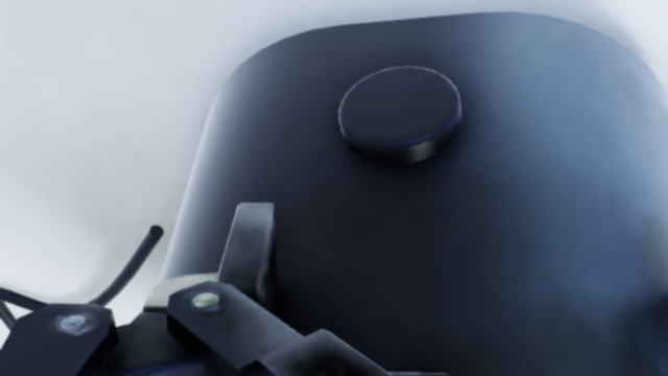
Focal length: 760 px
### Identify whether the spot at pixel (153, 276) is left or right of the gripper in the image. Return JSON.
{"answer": "left"}

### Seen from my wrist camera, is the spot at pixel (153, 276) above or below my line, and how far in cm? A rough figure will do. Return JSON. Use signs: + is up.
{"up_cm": -10}

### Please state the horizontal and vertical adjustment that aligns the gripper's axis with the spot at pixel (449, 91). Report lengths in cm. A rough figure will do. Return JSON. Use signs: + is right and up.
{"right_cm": 0, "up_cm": 2}

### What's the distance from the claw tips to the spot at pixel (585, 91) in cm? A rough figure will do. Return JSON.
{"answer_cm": 5}

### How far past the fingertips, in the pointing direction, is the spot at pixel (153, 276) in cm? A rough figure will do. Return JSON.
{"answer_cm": 14}

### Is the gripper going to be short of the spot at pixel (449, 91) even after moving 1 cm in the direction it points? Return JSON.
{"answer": true}

